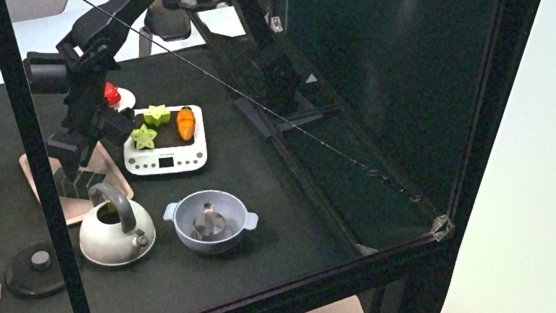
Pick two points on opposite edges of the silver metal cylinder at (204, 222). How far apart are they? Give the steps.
Real span ≈ 5.4 cm
Edge pixels: (193, 222), (225, 222)
Span in pixels = 225 - 193 = 32 px
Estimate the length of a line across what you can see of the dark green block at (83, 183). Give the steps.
Real span ≈ 5.1 cm
Edge pixels: (81, 199), (86, 171)
Span in pixels = √((86 - 81)² + (199 - 171)²) = 28 px
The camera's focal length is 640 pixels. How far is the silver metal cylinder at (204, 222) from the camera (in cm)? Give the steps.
Distance from the camera = focal length · real span / span in pixels = 640 · 5.4 / 32 = 108.0 cm
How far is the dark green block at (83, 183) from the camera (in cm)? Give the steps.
Distance from the camera = focal length · real span / span in pixels = 640 · 5.1 / 28 = 116.6 cm
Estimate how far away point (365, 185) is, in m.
1.198
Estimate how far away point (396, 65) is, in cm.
113.9
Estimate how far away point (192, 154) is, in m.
1.200
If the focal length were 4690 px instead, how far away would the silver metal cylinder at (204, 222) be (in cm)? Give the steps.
Distance from the camera = focal length · real span / span in pixels = 4690 · 5.4 / 32 = 791.4 cm
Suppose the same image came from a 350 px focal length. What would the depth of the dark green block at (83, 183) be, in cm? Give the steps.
Distance from the camera = focal length · real span / span in pixels = 350 · 5.1 / 28 = 63.7 cm
